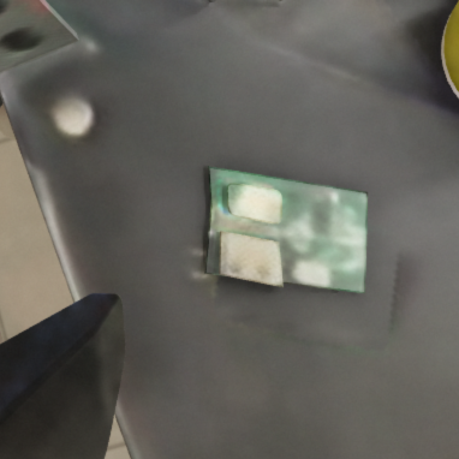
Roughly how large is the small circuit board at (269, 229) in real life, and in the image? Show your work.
Actual span ≈ 3.7 cm
Opposite edges: (209, 220), (366, 246)
Apparent span = √((366 - 209)² + (246 - 220)²) = 159 px
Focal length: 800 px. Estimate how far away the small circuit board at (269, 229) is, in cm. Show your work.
Depth = focal length · actual span / apparent span = 800 · 3.7 / 159 = 18.6 cm
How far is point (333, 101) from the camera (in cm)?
18.7
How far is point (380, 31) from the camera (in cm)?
18.6
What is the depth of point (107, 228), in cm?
19.0
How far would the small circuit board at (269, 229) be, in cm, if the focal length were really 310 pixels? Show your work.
Depth = focal length · actual span / apparent span = 310 · 3.7 / 159 = 7.2 cm
